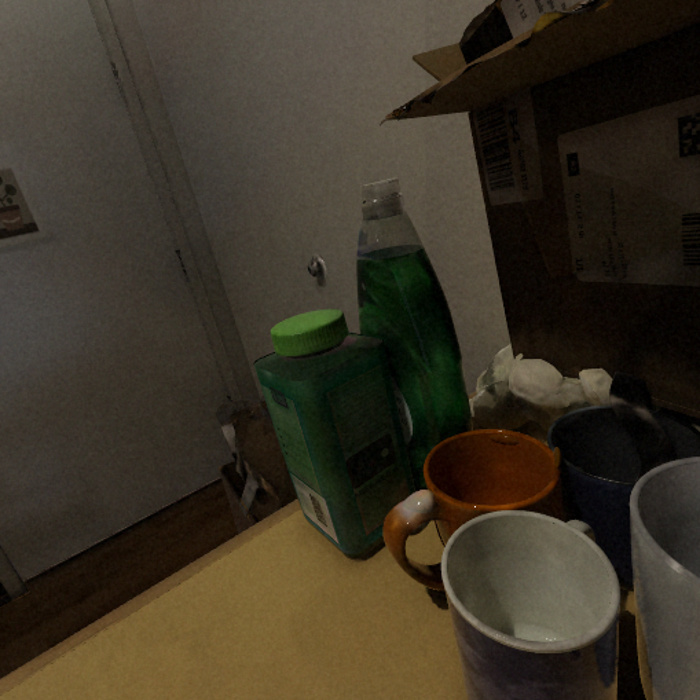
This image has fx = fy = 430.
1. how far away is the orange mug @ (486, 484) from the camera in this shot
~13.3 in
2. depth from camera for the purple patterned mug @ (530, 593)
~10.2 in
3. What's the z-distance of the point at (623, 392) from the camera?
~11.8 in
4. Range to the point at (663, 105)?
~9.0 in
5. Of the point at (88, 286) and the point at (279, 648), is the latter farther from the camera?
No
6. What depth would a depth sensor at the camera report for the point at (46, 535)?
~58.7 in
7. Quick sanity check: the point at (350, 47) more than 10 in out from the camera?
Yes
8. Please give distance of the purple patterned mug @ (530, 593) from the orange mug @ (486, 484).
~3.4 in
